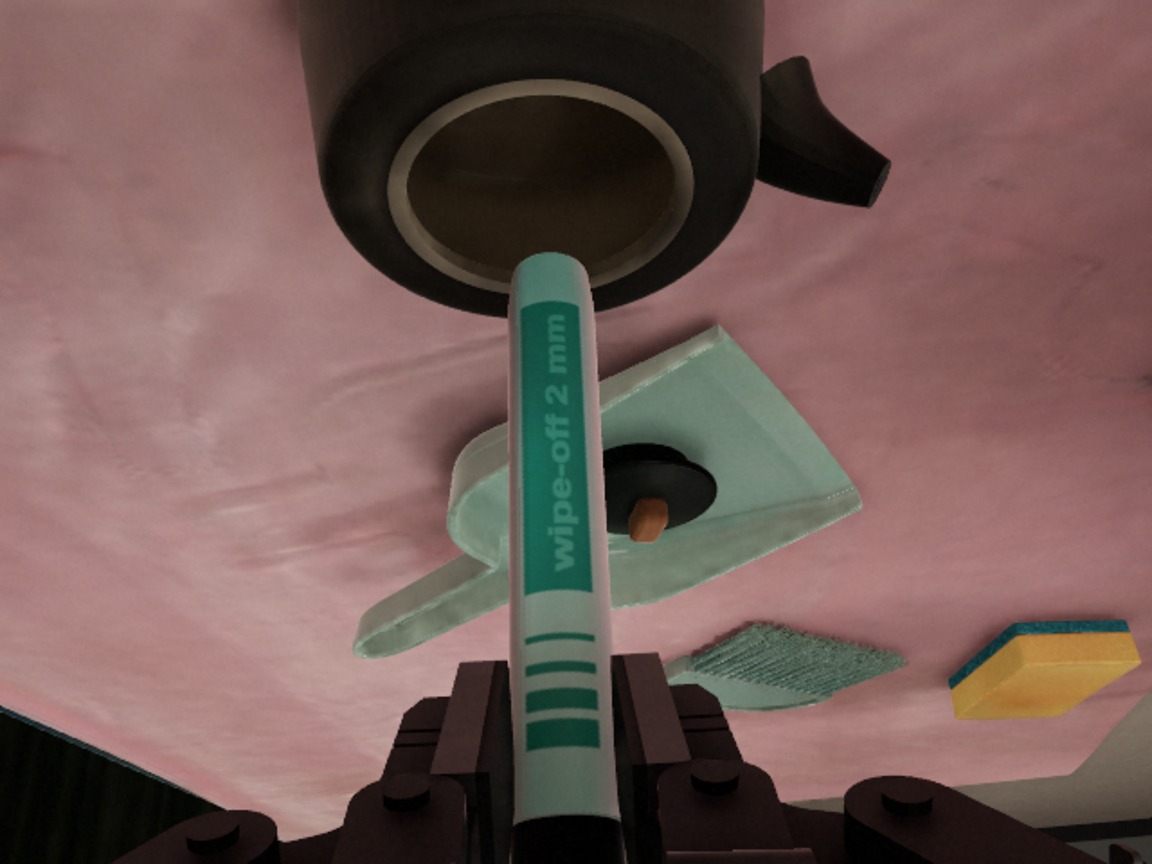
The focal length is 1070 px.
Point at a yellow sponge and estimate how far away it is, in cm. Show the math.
Position in the image: (1026, 674)
Edges: (956, 673), (1139, 665)
Size in the image = √((1139 - 956)² + (673 - 665)²) = 183 px
True size ≈ 10.5 cm
Distance from the camera = focal length · true size / size in the image = 1070 · 10.5 / 183 = 61.4 cm
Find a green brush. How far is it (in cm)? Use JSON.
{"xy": [798, 663], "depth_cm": 61.1}
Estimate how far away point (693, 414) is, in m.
0.384
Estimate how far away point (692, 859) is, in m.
0.088
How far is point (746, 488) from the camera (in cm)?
43.5
